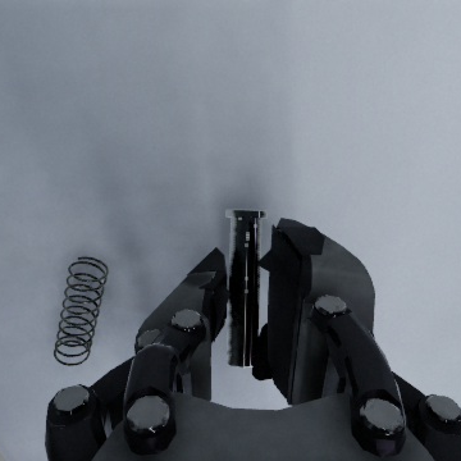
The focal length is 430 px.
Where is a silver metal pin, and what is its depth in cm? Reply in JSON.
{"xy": [247, 222], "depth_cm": 15.6}
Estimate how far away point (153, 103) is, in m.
0.16
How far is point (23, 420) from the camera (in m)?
0.23
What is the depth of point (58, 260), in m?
0.18
